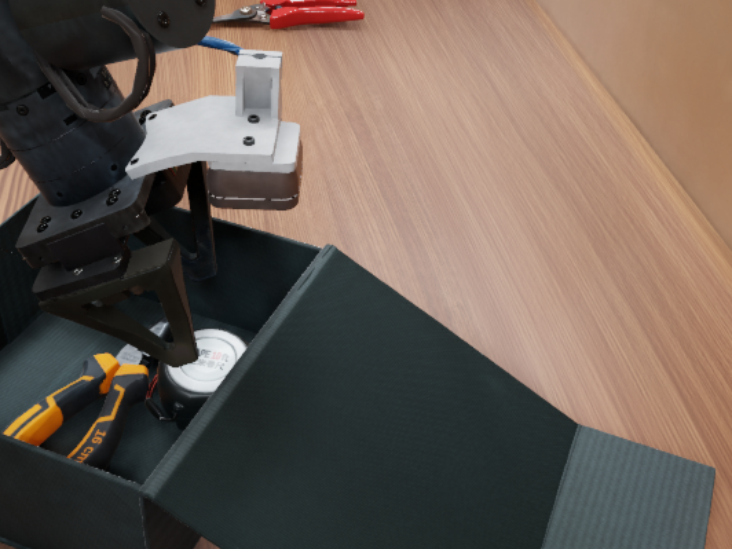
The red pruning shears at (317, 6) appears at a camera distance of 1.02 m.
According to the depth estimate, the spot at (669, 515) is 0.53 m from the camera.
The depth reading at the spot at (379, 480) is 0.48 m.
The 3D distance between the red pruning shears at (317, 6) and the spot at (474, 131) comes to 0.27 m.
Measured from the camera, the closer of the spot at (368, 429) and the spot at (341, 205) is the spot at (368, 429).
